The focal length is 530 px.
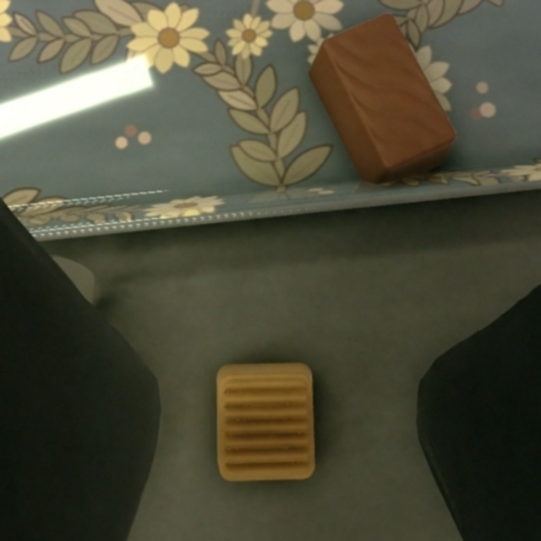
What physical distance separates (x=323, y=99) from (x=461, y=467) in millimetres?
91

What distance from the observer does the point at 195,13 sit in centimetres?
13.4

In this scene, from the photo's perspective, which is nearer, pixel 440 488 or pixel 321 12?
pixel 440 488

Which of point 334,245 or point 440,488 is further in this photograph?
point 334,245

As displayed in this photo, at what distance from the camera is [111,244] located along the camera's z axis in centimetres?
13.3

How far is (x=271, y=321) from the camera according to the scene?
0.13 m

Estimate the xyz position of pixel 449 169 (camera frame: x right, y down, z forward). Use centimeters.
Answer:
(4.4, -2.5, 13.1)

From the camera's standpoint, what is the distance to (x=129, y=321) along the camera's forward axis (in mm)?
131

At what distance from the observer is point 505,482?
0.06m

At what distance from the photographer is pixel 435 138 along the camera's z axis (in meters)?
0.12

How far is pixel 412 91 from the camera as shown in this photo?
11.7 cm

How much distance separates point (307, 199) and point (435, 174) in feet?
0.12

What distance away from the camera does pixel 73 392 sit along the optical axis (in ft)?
0.18

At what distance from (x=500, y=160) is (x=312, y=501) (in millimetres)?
96

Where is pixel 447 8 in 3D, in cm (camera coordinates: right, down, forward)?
(4.6, -6.8, 13.6)

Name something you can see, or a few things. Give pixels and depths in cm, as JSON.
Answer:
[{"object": "brown rectangular chocolate", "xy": [381, 62], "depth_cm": 11.8}, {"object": "golden brown chocolate", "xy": [247, 418], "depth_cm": 11.3}]

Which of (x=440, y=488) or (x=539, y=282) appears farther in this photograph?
(x=539, y=282)

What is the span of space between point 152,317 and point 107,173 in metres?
0.04
